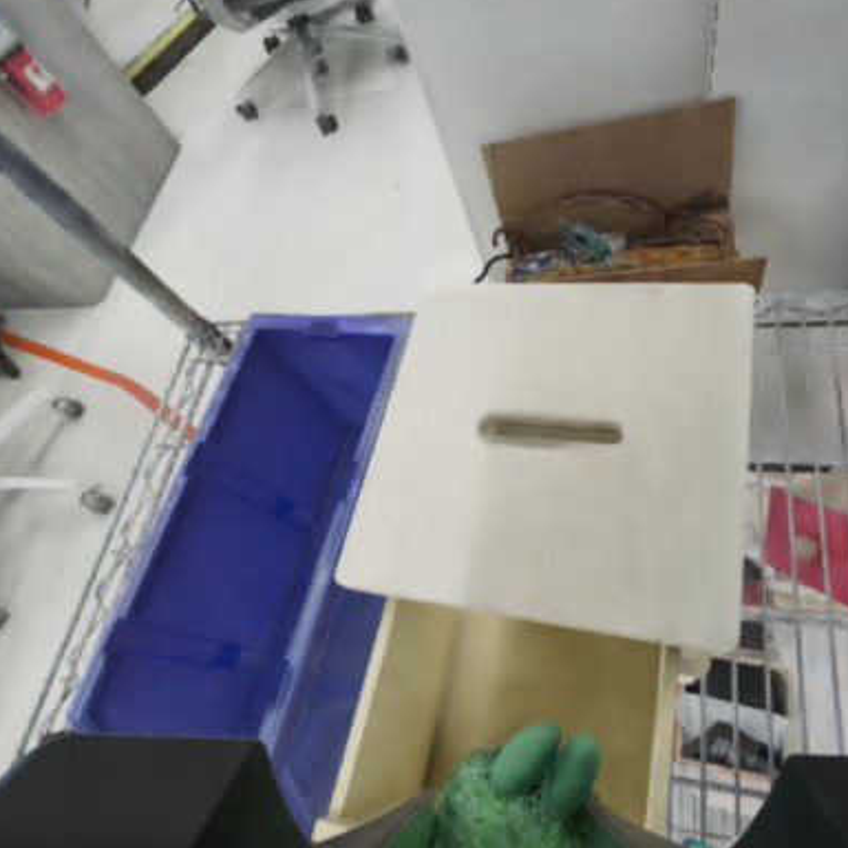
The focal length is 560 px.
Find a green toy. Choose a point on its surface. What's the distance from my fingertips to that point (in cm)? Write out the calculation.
Where the fingertips would meet: pixel (503, 805), depth ≈ 14.6 cm
Green toy: pixel (539, 811), depth ≈ 12.8 cm
Ahead = object depth - fingertip depth = 12.8 - 14.6 = -1.8 cm
Right of the fingertips ≈ 0.9 cm
Down from the fingertips ≈ -0.9 cm
Distance = √(ahead² + right² + down²) = √((-1.8)² + 0.9² + (-0.9)²) = 2.2 cm
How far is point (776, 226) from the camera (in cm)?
113.7
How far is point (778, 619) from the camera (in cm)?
39.4
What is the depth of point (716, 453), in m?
0.20
